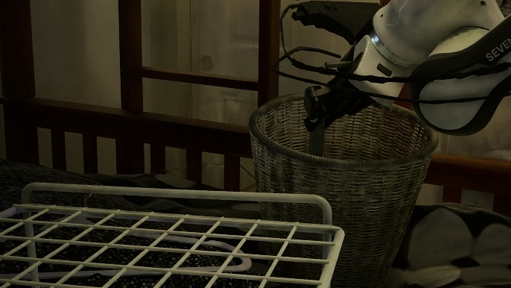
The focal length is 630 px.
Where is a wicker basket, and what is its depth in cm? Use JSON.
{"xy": [383, 243], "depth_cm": 92.9}
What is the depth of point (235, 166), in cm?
145.9
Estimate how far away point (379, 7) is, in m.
0.919
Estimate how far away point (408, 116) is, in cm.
103.3
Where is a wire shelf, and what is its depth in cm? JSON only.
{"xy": [328, 257], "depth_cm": 35.3}
